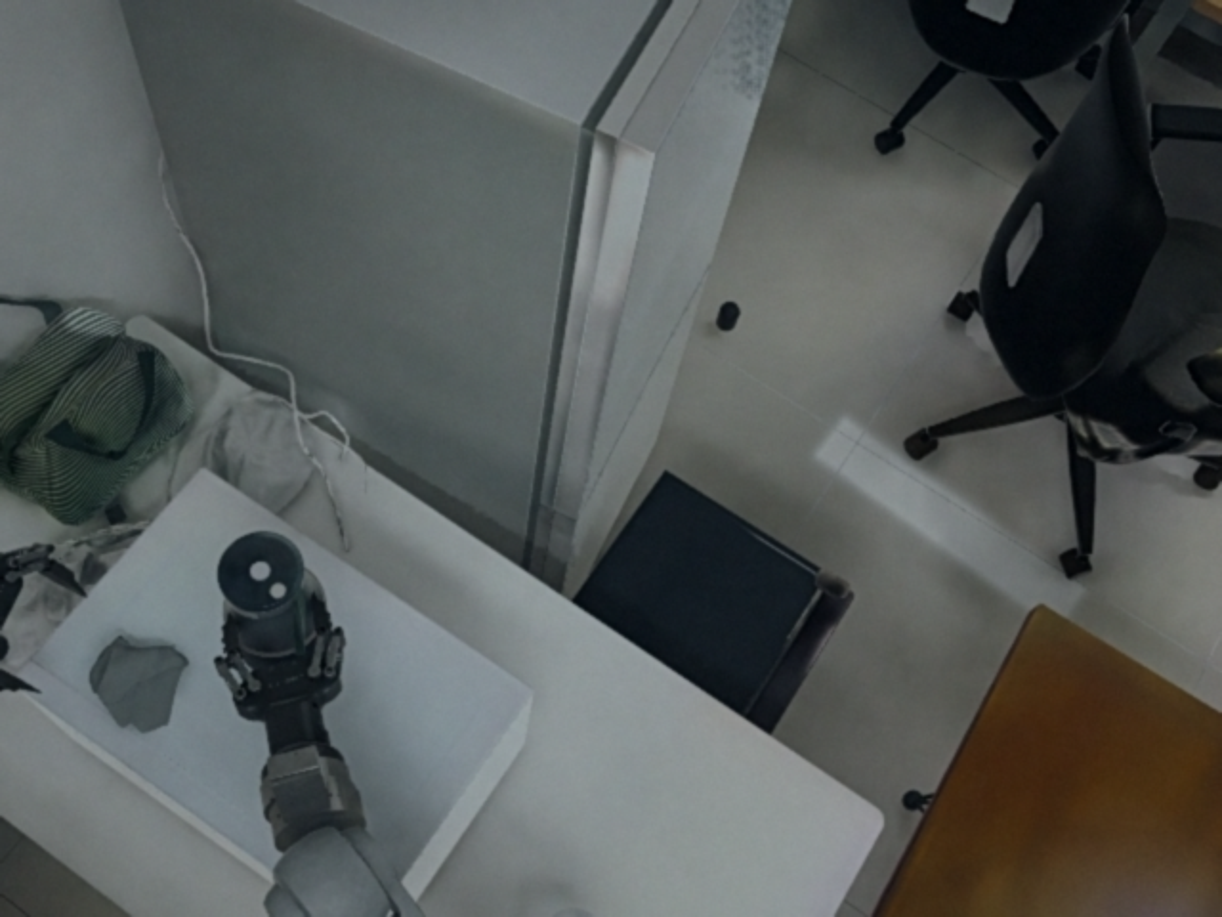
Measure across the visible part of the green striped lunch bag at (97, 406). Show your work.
Physical size ≈ 26.1 cm
Opposite edges: (97, 309), (97, 515)
Size in pixels = 515 - 309 = 206 px
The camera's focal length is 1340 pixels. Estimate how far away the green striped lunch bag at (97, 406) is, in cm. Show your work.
Depth = focal length × physical size / size in pixels = 1340 × 26.1 / 206 = 169.8 cm
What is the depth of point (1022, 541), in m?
2.684
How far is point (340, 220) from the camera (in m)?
1.459
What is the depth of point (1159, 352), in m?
2.377
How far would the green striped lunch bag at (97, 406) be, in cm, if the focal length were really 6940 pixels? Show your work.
Depth = focal length × physical size / size in pixels = 6940 × 26.1 / 206 = 879.3 cm
